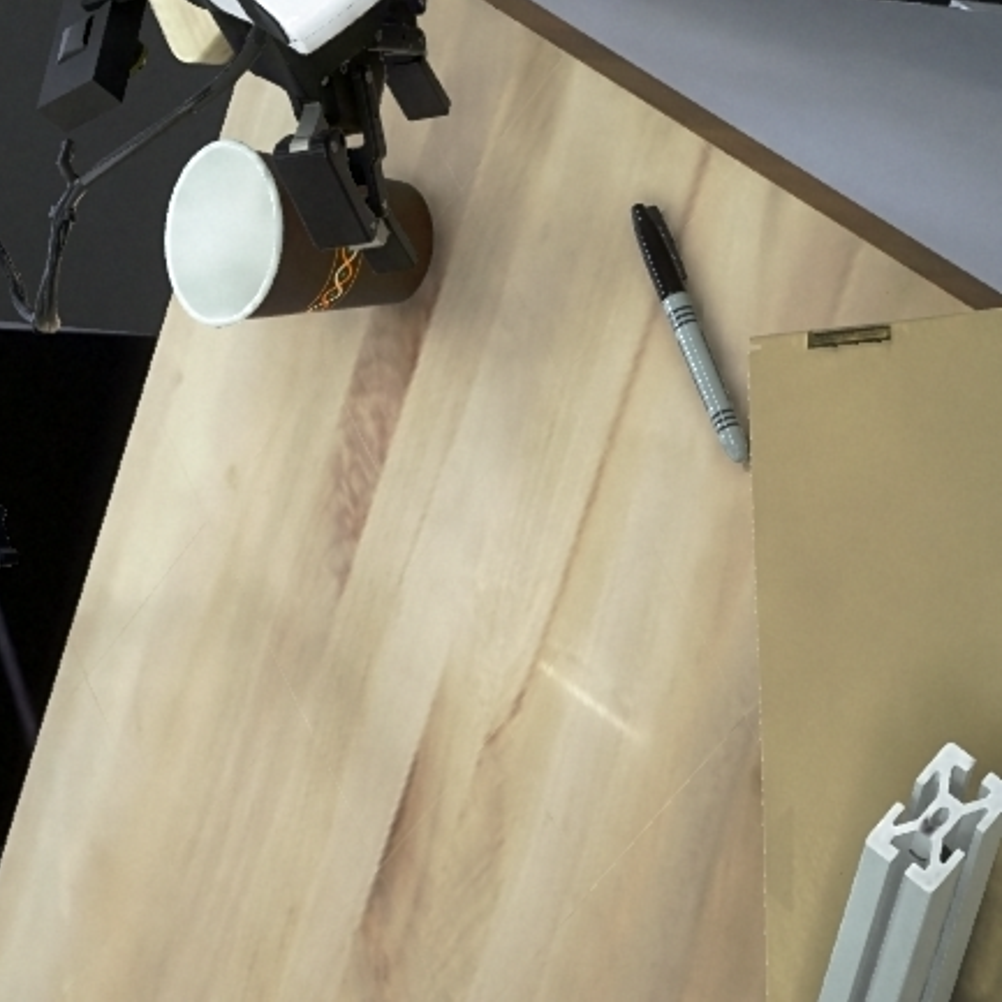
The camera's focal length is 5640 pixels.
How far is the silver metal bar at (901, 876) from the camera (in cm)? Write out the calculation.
Physical span ≈ 5.2 cm
Edges: (858, 863), (980, 902)
Apparent span = sqrt((980 - 858)^2 + (902 - 863)^2) = 128 px
Depth = focal length * physical span / apparent span = 5640 * 5.2 / 128 = 229.1 cm
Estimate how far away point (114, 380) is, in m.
4.295
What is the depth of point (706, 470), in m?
2.563
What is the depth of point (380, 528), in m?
2.748
